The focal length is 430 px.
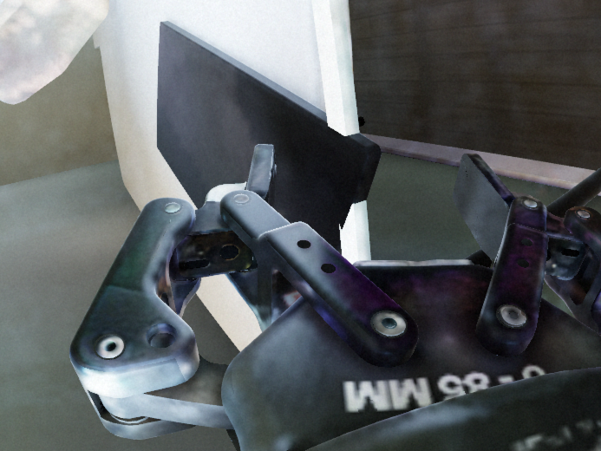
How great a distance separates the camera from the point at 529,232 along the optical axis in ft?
0.33

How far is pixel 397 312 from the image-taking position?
0.08 metres

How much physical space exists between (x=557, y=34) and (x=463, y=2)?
0.23 meters

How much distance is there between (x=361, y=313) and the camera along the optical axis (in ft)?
0.25

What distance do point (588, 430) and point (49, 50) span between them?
0.57 m

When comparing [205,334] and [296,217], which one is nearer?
[296,217]

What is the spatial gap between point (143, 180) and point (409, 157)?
0.58 m

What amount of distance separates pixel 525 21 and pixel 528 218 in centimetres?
73.6

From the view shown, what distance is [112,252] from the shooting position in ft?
1.99

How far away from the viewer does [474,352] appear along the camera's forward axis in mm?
77

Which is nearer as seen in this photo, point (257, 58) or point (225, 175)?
point (257, 58)

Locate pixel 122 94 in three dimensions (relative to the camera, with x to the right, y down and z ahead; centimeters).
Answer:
(-28.1, -20.0, 61.0)

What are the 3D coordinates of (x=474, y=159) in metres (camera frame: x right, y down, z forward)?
(0.066, -0.023, 0.151)

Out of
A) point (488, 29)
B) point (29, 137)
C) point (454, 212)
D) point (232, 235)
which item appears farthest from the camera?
point (29, 137)

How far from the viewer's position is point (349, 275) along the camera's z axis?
86mm

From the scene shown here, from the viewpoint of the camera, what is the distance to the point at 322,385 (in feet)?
0.23

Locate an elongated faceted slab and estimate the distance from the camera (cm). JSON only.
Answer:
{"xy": [46, 16], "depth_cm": 41.8}

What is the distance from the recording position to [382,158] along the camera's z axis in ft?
3.12
